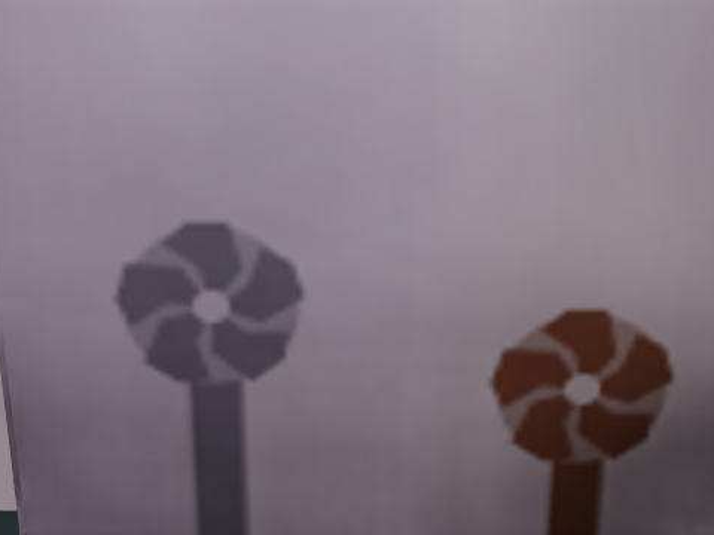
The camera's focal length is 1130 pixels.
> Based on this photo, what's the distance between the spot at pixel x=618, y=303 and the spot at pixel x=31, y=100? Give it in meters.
0.05 meters
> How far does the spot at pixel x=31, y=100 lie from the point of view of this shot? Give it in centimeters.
9 centimeters
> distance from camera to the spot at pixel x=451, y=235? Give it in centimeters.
9 centimeters
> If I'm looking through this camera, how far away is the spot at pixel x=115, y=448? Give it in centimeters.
10 centimeters
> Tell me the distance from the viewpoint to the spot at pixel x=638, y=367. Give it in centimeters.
10 centimeters
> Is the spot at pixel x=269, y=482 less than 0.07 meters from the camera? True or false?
false
